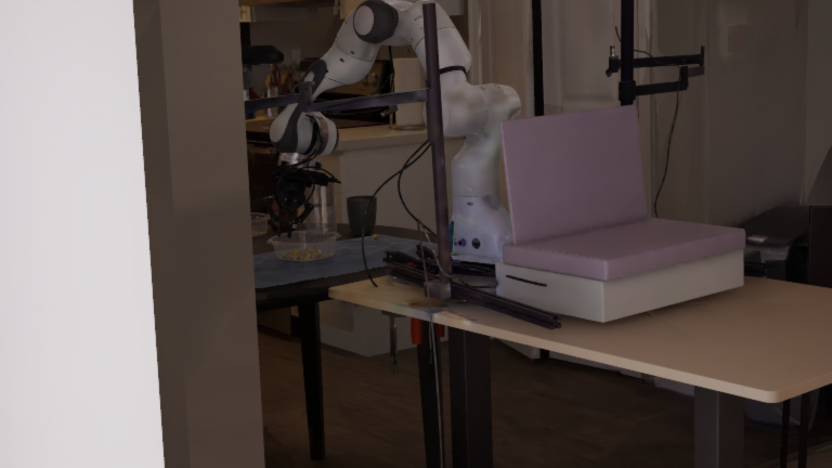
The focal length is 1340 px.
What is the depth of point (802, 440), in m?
3.300
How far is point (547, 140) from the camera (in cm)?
275.9
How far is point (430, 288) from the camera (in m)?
2.797
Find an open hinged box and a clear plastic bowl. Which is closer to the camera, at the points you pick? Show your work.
Open hinged box: at (598, 210), depth ≈ 284.8 cm
Clear plastic bowl: at (316, 245), depth ≈ 347.7 cm
Depths: 284.8 < 347.7
Closer to the camera: open hinged box
